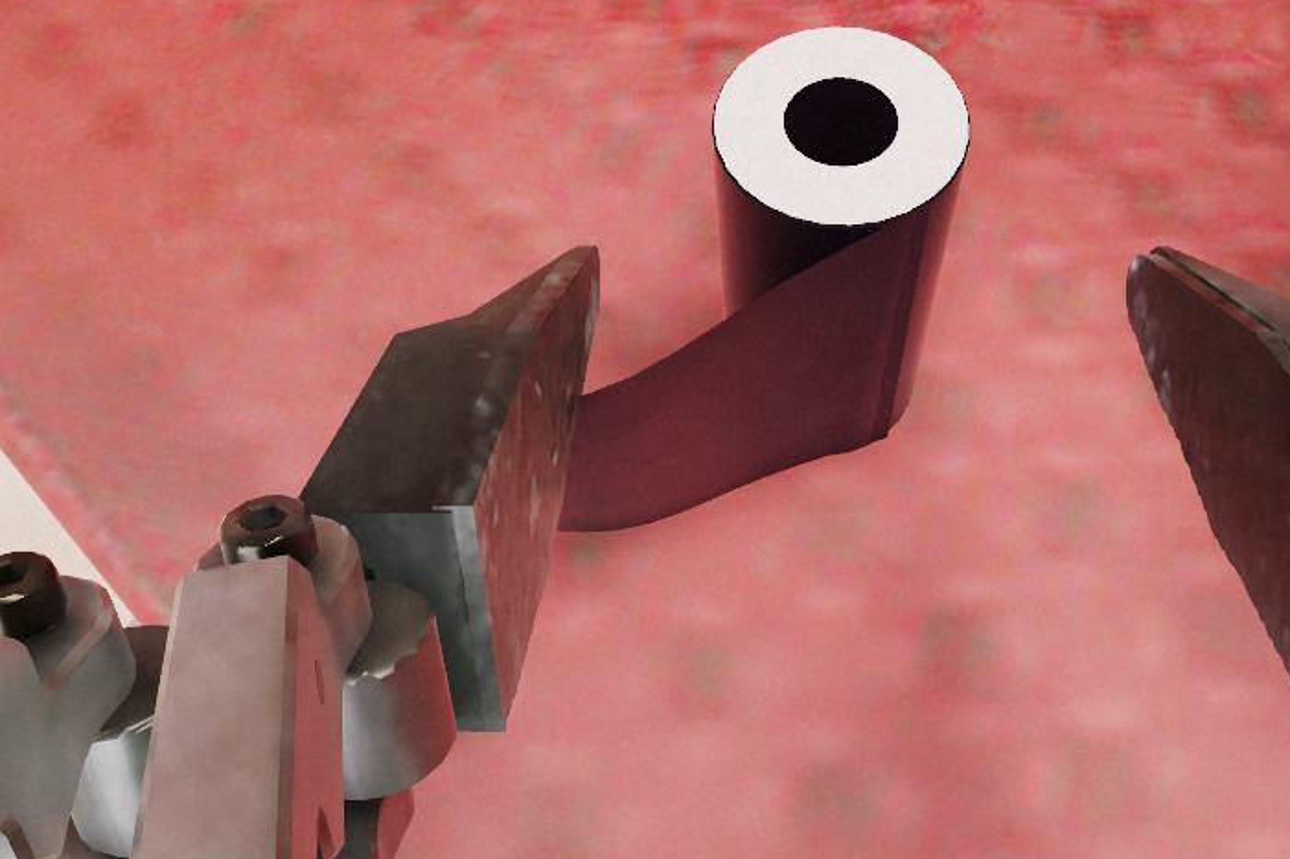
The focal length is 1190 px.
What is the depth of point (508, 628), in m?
0.09
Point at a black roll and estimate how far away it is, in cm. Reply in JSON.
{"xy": [843, 146], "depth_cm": 14.7}
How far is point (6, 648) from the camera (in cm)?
5.7
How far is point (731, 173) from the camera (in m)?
0.13
